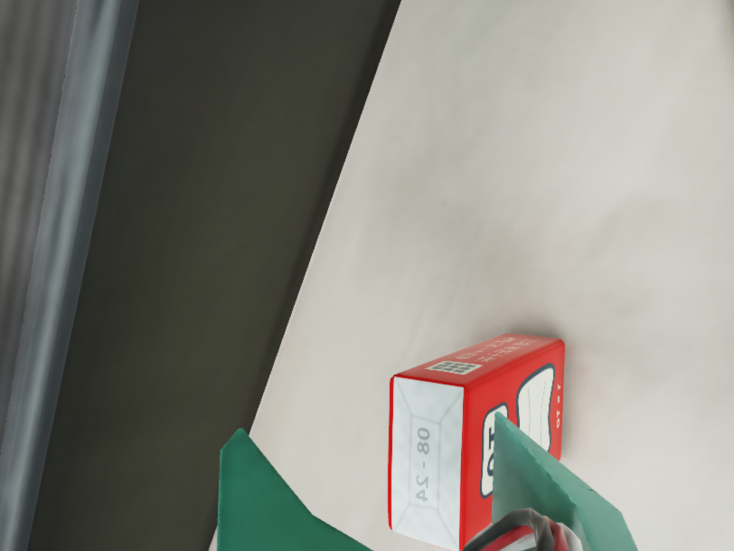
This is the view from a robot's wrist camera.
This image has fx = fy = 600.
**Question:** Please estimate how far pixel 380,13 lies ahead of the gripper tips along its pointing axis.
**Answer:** 14.2 centimeters

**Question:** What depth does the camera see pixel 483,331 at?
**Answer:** 24.7 centimeters

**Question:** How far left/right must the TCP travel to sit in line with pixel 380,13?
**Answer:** left 2.3 centimeters

